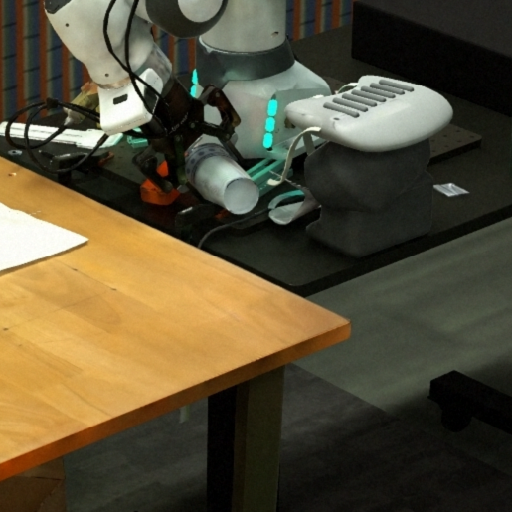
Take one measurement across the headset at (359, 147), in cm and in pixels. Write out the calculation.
Real span ≈ 22.2 cm
Endpoints: (339, 251), (374, 75)
Apparent span = √((374 - 339)² + (251 - 75)²) = 179 px
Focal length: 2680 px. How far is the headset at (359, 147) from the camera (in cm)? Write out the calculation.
Distance from the camera = focal length × real span / apparent span = 2680 × 22.2 / 179 = 332.4 cm
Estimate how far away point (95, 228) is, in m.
3.136
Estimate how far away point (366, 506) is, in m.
4.244
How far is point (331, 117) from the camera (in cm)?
318.3
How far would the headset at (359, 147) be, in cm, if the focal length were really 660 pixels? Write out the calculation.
Distance from the camera = focal length × real span / apparent span = 660 × 22.2 / 179 = 81.9 cm
